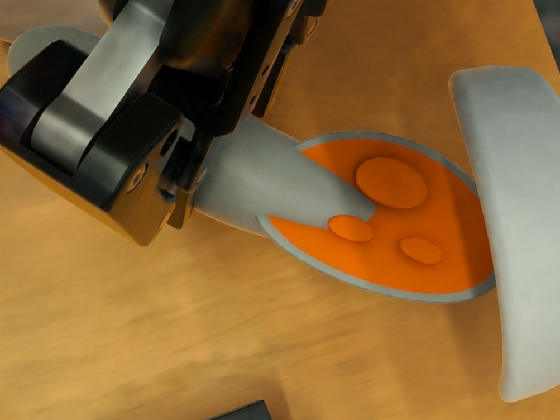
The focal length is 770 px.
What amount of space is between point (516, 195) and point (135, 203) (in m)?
0.092

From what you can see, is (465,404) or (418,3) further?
(418,3)

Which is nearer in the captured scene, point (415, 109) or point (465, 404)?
point (465, 404)

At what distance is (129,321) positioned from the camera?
0.299 meters

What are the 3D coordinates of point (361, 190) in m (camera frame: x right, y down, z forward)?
(0.024, -0.006, 0.222)

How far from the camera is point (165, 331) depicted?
299 millimetres

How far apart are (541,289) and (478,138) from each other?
1.55 inches

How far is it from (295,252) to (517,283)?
6.7 cm

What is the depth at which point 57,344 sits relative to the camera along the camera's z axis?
294 millimetres

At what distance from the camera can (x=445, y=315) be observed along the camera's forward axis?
315 mm

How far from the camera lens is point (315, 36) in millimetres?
332

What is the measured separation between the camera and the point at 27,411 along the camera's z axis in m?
0.287

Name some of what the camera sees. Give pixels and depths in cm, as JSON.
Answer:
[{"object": "controller", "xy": [553, 265], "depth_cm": 18.2}]

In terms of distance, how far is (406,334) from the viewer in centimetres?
31.1

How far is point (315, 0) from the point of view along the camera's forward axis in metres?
0.190

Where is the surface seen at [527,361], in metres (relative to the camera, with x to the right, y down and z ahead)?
(0.063, 0.038, 0.192)

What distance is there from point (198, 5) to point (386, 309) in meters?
0.206

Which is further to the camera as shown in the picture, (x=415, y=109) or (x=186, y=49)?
(x=415, y=109)
